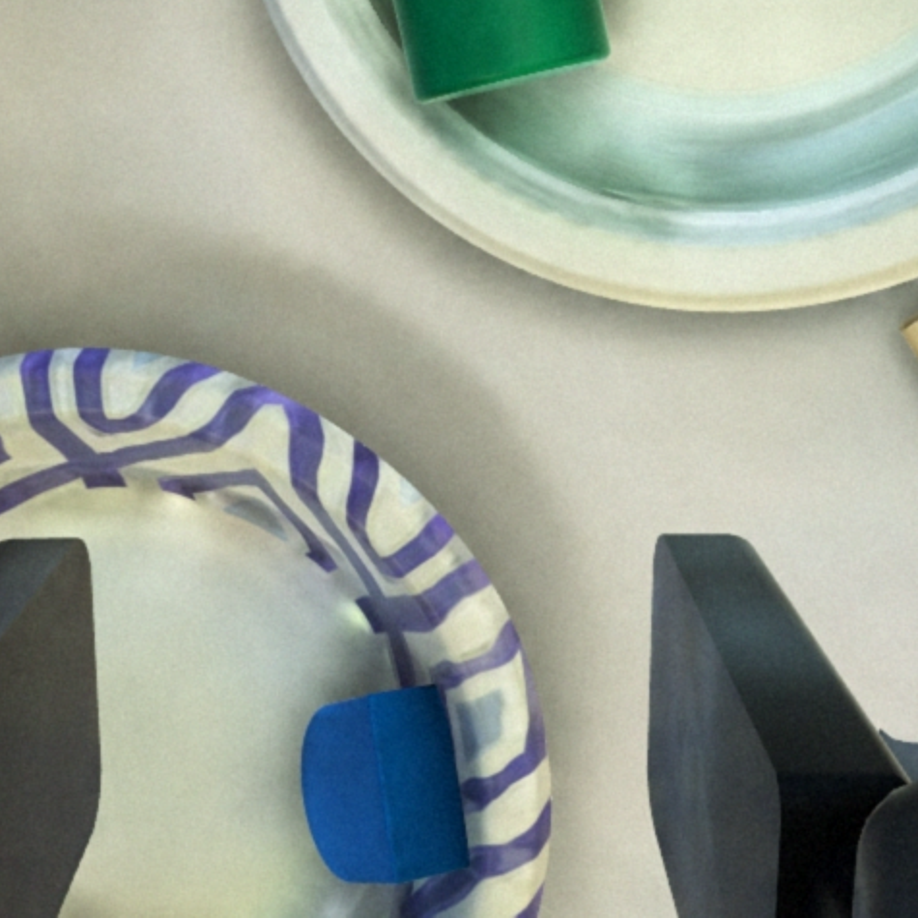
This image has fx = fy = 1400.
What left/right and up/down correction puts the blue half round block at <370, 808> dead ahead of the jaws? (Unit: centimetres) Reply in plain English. It needs 0.6 cm left and 7.4 cm down.
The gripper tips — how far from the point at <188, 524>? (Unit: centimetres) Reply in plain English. Around 16.3 cm to the point at <188, 524>.
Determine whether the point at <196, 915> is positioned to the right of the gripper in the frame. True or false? false
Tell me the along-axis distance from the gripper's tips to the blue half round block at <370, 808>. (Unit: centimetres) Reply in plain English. Estimated 11.6 cm.
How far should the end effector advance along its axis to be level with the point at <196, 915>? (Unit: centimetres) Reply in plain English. 14.5 cm along the approach axis.
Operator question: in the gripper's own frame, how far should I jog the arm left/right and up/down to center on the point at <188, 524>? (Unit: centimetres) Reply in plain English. Go 4.1 cm left and 3.7 cm down.
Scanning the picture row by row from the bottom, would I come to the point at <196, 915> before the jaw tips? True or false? True.
